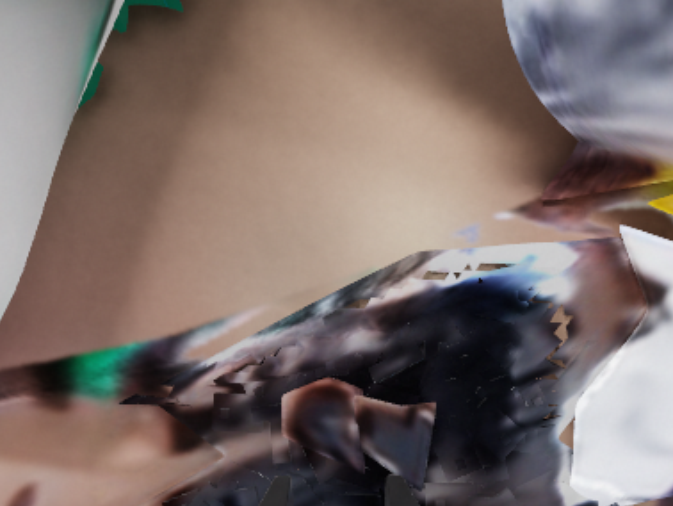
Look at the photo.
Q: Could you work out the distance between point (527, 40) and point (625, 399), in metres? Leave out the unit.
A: 0.127
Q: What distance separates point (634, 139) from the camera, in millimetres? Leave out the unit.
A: 145
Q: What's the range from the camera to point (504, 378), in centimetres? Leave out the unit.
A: 15.9
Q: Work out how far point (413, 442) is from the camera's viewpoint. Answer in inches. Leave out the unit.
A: 5.9
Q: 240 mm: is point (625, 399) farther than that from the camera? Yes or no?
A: no
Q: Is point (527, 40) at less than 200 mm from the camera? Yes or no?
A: yes
